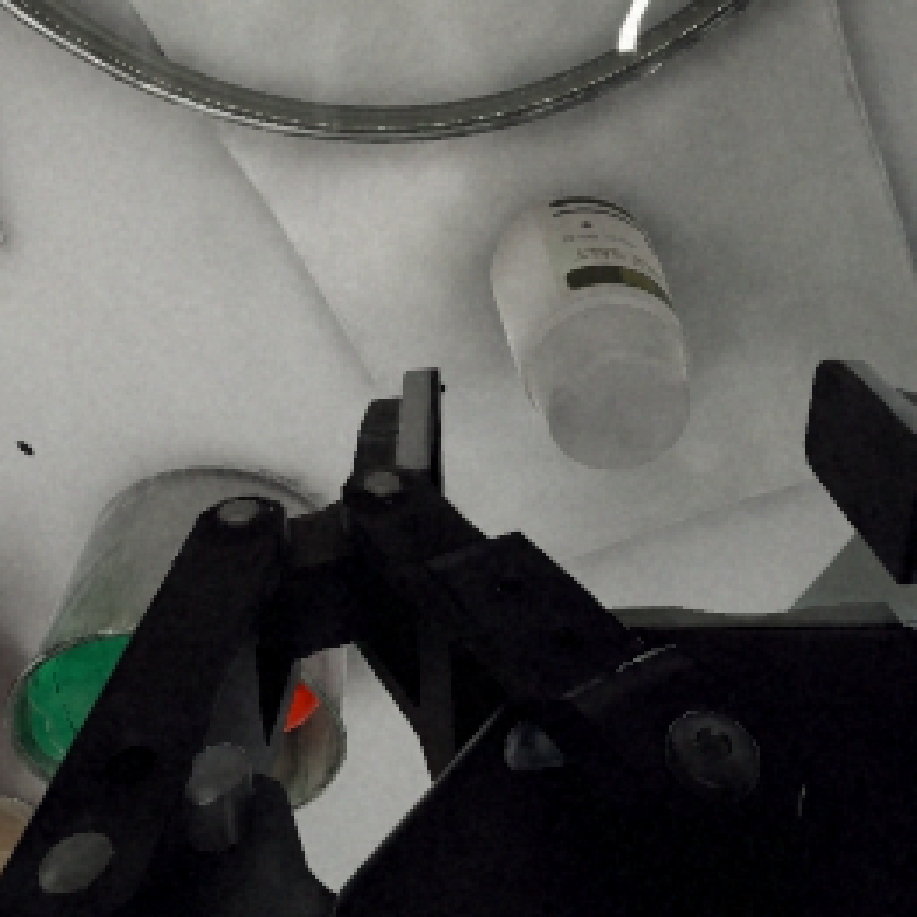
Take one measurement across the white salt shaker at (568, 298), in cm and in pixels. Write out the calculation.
True size: about 3.8 cm
Opposite edges: (503, 321), (660, 266)
Size in the image = sqrt((660 - 503)^2 + (321 - 266)^2) = 166 px
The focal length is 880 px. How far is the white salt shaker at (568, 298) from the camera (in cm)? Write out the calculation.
Distance = focal length * true size / size in the image = 880 * 3.8 / 166 = 20.1 cm
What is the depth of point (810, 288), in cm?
23.7
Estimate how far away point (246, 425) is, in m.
0.27
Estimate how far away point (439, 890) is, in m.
0.07
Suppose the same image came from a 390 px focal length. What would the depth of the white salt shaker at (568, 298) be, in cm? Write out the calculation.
Distance = focal length * true size / size in the image = 390 * 3.8 / 166 = 8.9 cm
